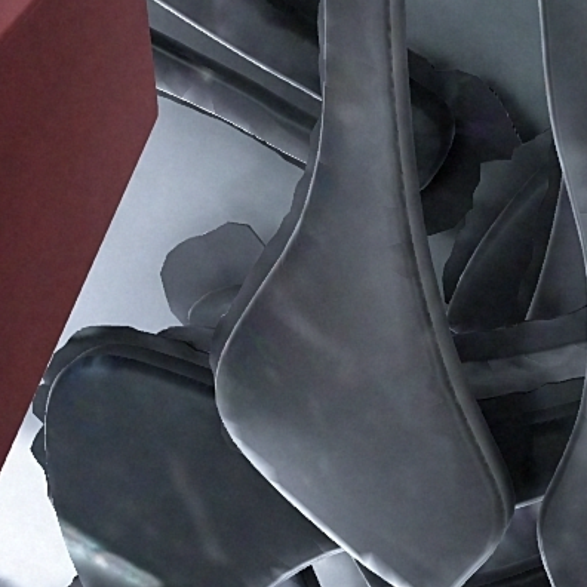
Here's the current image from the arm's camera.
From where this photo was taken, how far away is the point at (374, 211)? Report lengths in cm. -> 21.5 cm.
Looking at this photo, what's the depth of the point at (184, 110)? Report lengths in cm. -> 34.5 cm.
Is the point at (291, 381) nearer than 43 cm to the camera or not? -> Yes.
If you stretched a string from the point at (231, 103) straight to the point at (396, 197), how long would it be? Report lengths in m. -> 0.097 m.
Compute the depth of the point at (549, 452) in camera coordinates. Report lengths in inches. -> 9.8 in.
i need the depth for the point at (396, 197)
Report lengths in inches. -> 8.2 in.
